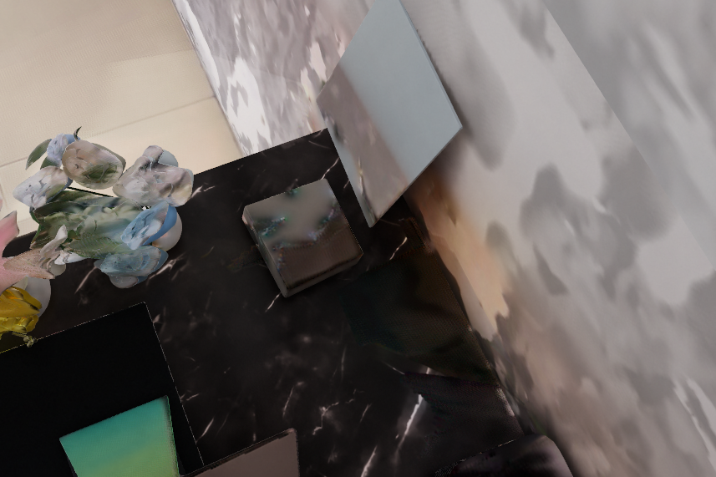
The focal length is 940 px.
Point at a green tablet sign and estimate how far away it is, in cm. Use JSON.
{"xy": [147, 470], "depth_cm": 107.3}
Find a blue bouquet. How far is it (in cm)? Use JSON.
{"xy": [128, 256], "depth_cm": 119.6}
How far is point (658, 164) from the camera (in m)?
0.87
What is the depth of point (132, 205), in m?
1.23
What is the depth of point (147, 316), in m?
1.27
